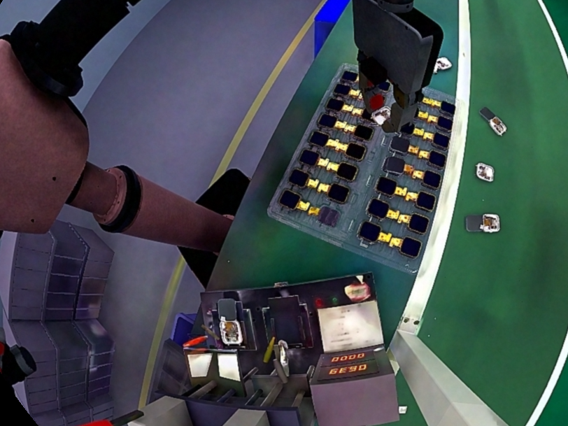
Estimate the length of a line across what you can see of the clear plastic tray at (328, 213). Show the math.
Actual span ≈ 33.4 cm
Edges: (302, 135), (446, 190)
Span in the image = √((446 - 302)² + (190 - 135)²) = 154 px
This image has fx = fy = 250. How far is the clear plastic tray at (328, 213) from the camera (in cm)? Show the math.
Distance from the camera = focal length × actual span / span in the image = 250 × 33.4 / 154 = 54.2 cm
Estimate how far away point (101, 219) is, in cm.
42.1
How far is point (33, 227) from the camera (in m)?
0.235
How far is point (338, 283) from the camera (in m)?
0.388
